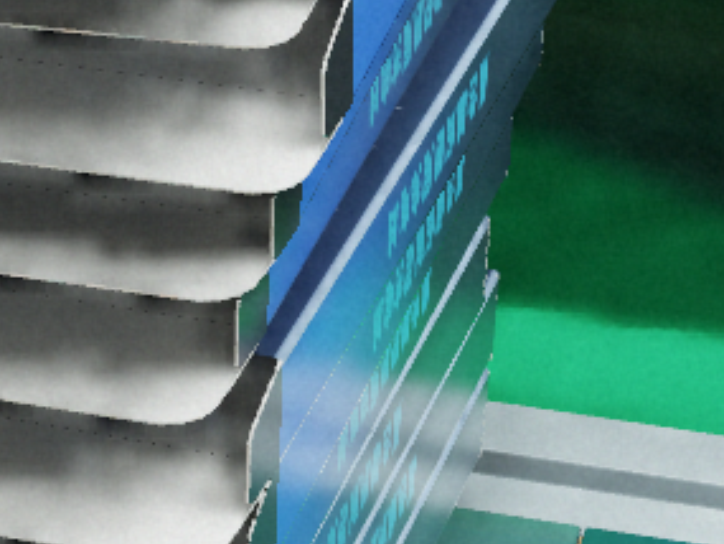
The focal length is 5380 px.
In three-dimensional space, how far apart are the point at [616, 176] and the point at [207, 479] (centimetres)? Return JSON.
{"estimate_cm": 31.3}
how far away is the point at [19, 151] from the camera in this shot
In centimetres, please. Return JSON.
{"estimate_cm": 67.0}
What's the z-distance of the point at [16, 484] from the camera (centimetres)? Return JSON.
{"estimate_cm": 69.7}
